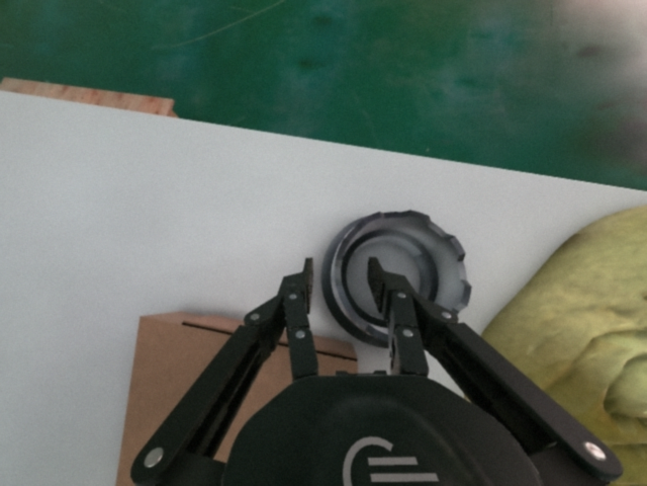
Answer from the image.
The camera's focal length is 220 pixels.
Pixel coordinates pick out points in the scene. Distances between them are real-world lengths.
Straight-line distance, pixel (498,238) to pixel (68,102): 0.532m.
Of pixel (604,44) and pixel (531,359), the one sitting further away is pixel (604,44).
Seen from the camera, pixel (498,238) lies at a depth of 0.225m.
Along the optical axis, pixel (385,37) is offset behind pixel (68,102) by 0.887m.
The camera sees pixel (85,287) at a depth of 0.230m.
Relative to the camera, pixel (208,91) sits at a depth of 1.138m.
